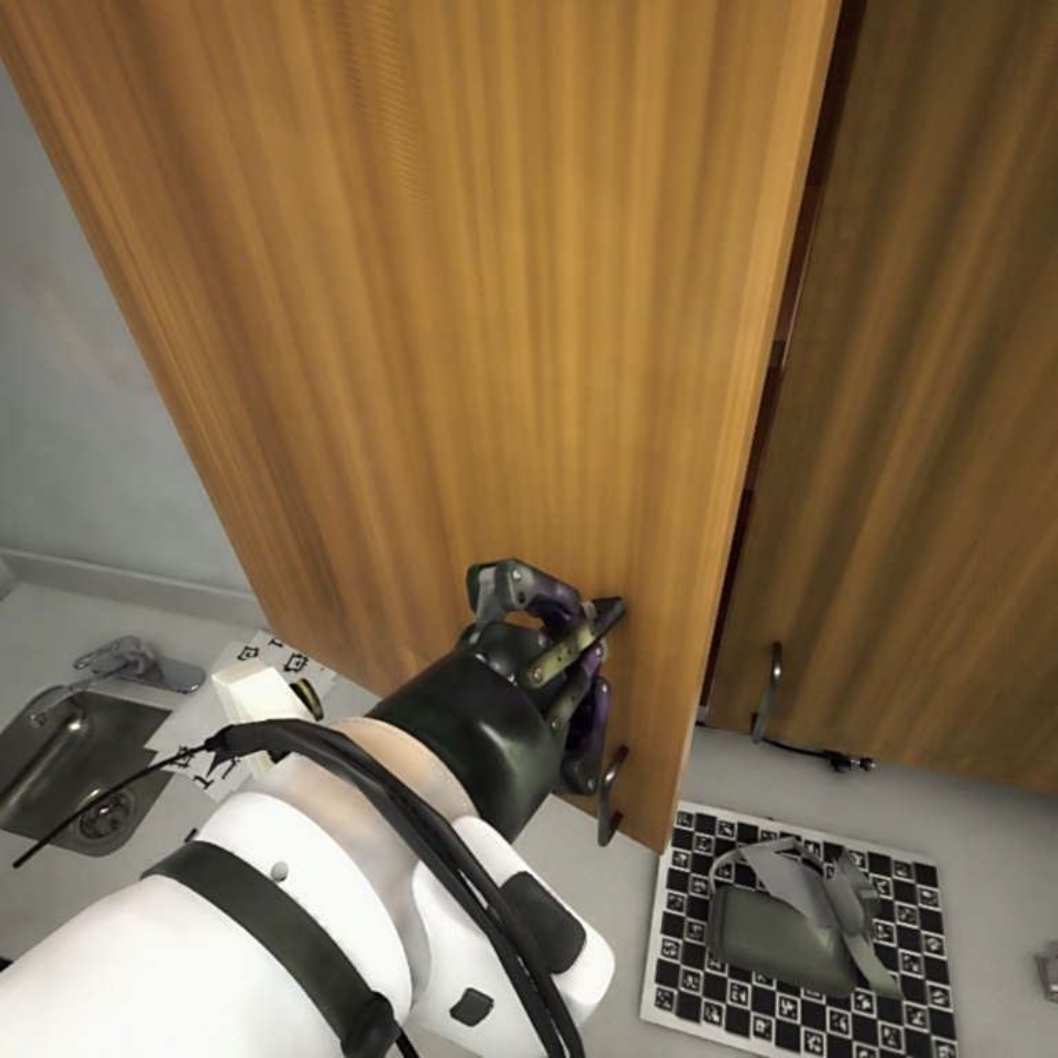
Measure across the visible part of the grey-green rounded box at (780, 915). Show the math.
True span ≈ 20.5 cm
Edge pixels: (710, 913), (873, 919)
Apparent span = √((873 − 710)² + (919 − 913)²) = 163 px
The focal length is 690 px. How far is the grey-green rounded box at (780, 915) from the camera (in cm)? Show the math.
Depth = focal length × true span / apparent span = 690 × 20.5 / 163 = 86.8 cm
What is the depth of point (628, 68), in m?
0.225
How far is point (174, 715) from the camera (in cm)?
127.5
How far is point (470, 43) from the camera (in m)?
0.248
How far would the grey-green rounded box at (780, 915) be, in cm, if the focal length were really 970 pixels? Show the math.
Depth = focal length × true span / apparent span = 970 × 20.5 / 163 = 122.0 cm
